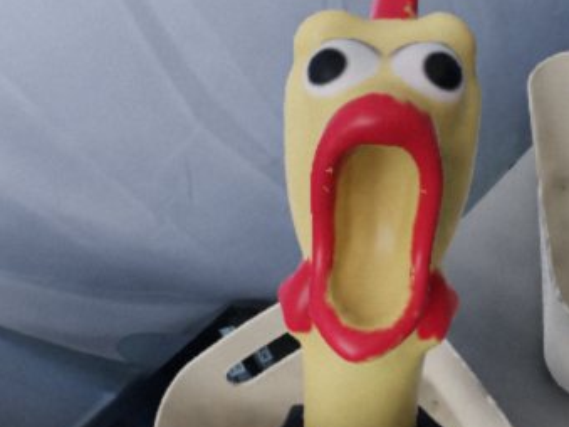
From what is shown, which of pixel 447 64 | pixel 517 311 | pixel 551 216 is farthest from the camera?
pixel 551 216

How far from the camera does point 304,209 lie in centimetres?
6.9

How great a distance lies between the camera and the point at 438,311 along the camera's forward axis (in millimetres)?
64

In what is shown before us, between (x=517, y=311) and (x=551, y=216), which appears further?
(x=551, y=216)

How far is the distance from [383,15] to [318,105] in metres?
0.026

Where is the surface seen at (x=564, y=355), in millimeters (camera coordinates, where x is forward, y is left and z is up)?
(201, -168, -84)

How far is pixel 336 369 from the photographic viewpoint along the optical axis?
0.218ft

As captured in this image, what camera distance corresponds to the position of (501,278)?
33.2 centimetres

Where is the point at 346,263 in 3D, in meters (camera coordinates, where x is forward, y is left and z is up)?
(0.061, -0.009, -0.007)

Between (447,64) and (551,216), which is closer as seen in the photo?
(447,64)

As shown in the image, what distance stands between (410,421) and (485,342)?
0.279 metres

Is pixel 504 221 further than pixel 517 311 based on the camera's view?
Yes

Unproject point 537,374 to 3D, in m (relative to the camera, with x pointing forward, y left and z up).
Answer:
(0.268, -0.198, -0.125)

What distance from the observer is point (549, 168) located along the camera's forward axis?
0.340 m

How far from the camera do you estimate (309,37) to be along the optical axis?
6.0 centimetres

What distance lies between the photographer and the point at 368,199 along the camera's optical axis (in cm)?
6.0

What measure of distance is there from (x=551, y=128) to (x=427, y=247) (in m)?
0.342

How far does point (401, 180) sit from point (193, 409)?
24.8 cm

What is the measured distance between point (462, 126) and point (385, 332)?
0.101ft

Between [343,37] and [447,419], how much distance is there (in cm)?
30.9

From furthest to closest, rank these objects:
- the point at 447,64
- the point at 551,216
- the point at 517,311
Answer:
the point at 551,216
the point at 517,311
the point at 447,64

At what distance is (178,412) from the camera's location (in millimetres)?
240

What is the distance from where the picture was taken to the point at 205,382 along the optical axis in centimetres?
25.4
